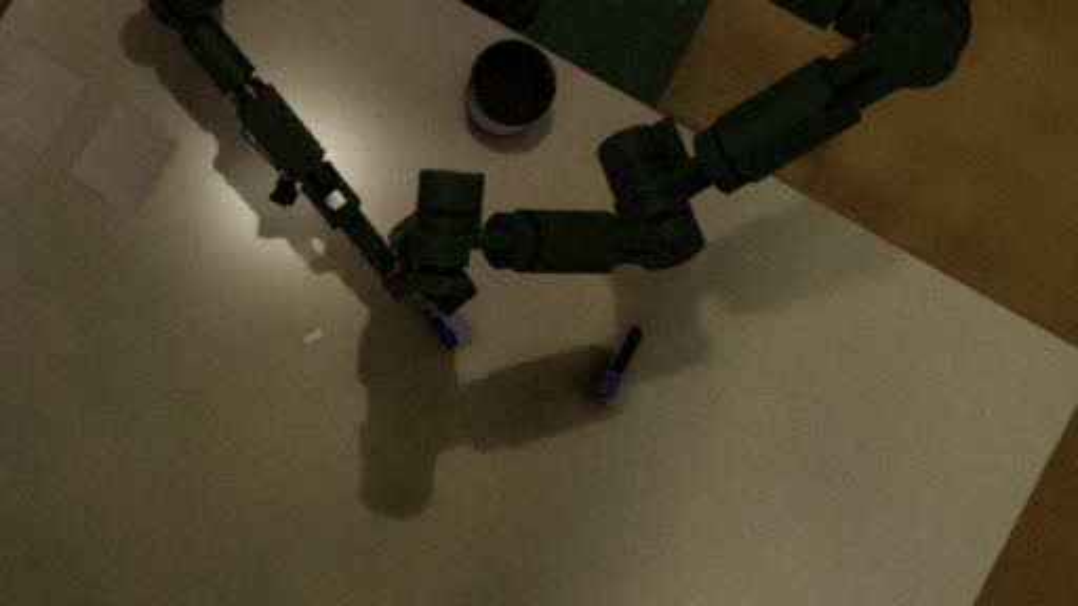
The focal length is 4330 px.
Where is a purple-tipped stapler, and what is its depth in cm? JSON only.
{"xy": [607, 394], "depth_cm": 455.3}
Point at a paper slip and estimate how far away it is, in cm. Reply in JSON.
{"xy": [110, 156], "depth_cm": 456.2}
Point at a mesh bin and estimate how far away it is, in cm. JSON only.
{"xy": [491, 104], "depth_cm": 461.9}
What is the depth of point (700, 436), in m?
4.60
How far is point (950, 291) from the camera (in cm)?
465.7
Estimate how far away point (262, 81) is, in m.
4.59
